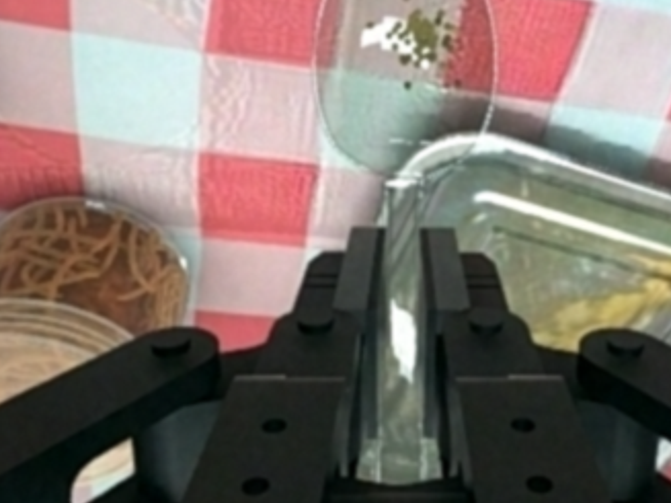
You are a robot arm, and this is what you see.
### Looking at the image, is the clear round jar @ <37, 263> situated on the gripper's left or right?
left

### how far in front of the tool tip is the clear round jar @ <37, 263>, along the approach
Round it.
11 cm

